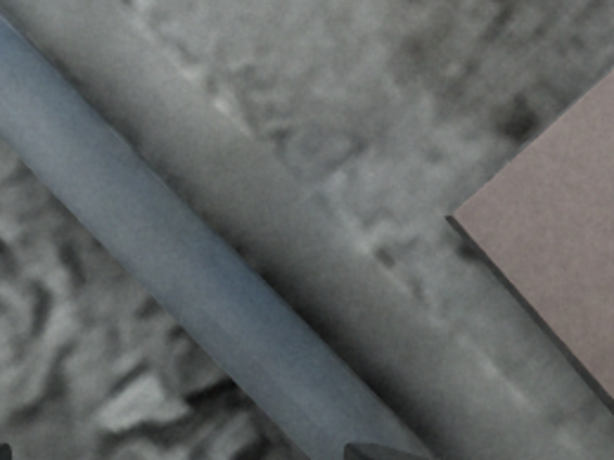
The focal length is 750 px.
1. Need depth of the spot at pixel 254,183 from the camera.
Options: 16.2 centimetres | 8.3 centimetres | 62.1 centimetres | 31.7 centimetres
16.2 centimetres
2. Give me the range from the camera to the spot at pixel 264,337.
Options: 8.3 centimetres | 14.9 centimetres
14.9 centimetres
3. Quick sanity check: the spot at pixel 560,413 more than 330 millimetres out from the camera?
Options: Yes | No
No
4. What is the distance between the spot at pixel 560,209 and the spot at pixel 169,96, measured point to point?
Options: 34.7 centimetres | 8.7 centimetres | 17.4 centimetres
8.7 centimetres
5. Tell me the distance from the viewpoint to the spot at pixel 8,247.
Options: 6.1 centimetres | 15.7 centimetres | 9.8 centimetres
15.7 centimetres
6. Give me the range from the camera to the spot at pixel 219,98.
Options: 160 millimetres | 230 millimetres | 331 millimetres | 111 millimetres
160 millimetres
